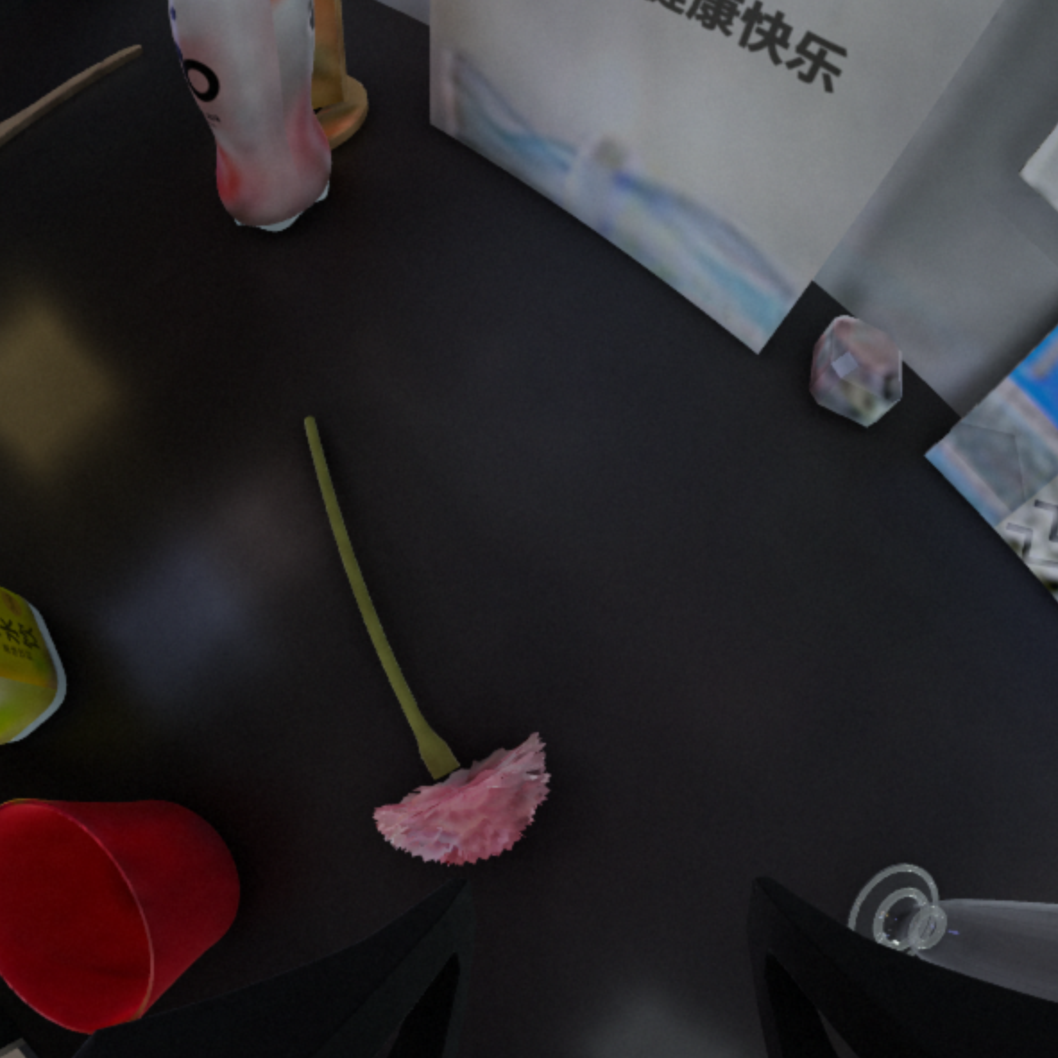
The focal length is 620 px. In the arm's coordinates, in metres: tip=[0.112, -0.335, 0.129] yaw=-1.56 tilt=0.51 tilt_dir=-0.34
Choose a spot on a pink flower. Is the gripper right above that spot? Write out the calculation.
Pink flower: pixel (455, 819)
Going straight down, the gripper lands at: (544, 817)
Gap right in the picture ≈ -0.031 m
Gap up in the picture ≈ 0.006 m
Picture right, in the arm's axes = (cos(yaw), sin(yaw)) = (cos(-1.56), sin(-1.56)) = (0.011, -1.000)
Picture up, in the arm's axes = (-sin(yaw), cos(yaw)) = (1.000, 0.011)
Move = gap right × picture right + gap up × picture up = -0.031 × (0.011, -1.000) + 0.006 × (1.000, 0.011) = (0.006, 0.031) m
Goal = tip + move = (0.112, -0.335) + (0.006, 0.031) = (0.118, -0.304) m
Length of the move = √(0.006² + 0.031²) = 0.032 m
Lined up (within 0.02 m)? 0.032 ≥ 0.02, so no
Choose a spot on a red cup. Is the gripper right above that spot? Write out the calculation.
Red cup: pixel (99, 930)
Going straight down, the gripper lands at: (544, 817)
Gap right in the picture ≈ -0.169 m
Gap up in the picture ≈ -0.064 m
Picture right, in the arm's axes = (cos(yaw), sin(yaw)) = (cos(-1.56), sin(-1.56)) = (0.011, -1.000)
Picture up, in the arm's axes = (-sin(yaw), cos(yaw)) = (1.000, 0.011)
Move = gap right × picture right + gap up × picture up = -0.169 × (0.011, -1.000) + (-0.064) × (1.000, 0.011) = (-0.066, 0.168) m
Goal = tip + move = (0.112, -0.335) + (-0.066, 0.168) = (0.046, -0.167) m
Length of the move = √((-0.066)² + 0.168²) = 0.180 m
Lined up (within 0.02 m)? 0.180 ≥ 0.02, so no
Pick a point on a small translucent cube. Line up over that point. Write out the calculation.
Small translucent cube: pixel (856, 367)
Going straight down, the gripper lands at: (544, 817)
Gap right in the picture ≈ 0.141 m
Gap up in the picture ≈ 0.193 m
Picture right, in the arm's axes = (cos(yaw), sin(yaw)) = (cos(-1.56), sin(-1.56)) = (0.011, -1.000)
Picture up, in the arm's axes = (-sin(yaw), cos(yaw)) = (1.000, 0.011)
Move = gap right × picture right + gap up × picture up = 0.141 × (0.011, -1.000) + 0.193 × (1.000, 0.011) = (0.195, -0.139) m
Goal = tip + move = (0.112, -0.335) + (0.195, -0.139) = (0.307, -0.474) m
Length of the move = √(0.195² + (-0.139)²) = 0.239 m
Lined up before moving (within 0.02 m)? 0.239 ≥ 0.02, so no
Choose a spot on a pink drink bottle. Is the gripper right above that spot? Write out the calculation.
Pink drink bottle: pixel (212, 4)
Going straight down, the gripper lands at: (544, 817)
Gap right in the picture ≈ -0.163 m
Gap up in the picture ≈ 0.273 m
Picture right, in the arm's axes = (cos(yaw), sin(yaw)) = (cos(-1.56), sin(-1.56)) = (0.011, -1.000)
Picture up, in the arm's axes = (-sin(yaw), cos(yaw)) = (1.000, 0.011)
Move = gap right × picture right + gap up × picture up = -0.163 × (0.011, -1.000) + 0.273 × (1.000, 0.011) = (0.271, 0.166) m
Goal = tip + move = (0.112, -0.335) + (0.271, 0.166) = (0.383, -0.169) m
Length of the move = √(0.271² + 0.166²) = 0.318 m
Lined up (within 0.02 m)? 0.318 ≥ 0.02, so no
